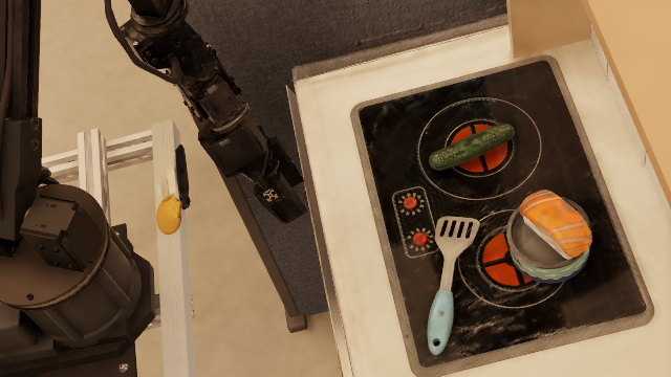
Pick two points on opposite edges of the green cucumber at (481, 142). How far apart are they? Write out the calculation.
True size ≈ 7.9 cm
Edges: (430, 165), (513, 128)
Size in pixels = sqrt((513 - 430)^2 + (165 - 128)^2) = 91 px
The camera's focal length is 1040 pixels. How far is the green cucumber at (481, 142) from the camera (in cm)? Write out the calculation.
Distance from the camera = focal length * true size / size in pixels = 1040 * 7.9 / 91 = 90.3 cm
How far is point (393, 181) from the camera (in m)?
0.913
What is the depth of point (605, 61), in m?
0.925
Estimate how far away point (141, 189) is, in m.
1.827
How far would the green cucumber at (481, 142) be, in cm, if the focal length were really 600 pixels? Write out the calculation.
Distance from the camera = focal length * true size / size in pixels = 600 * 7.9 / 91 = 52.1 cm
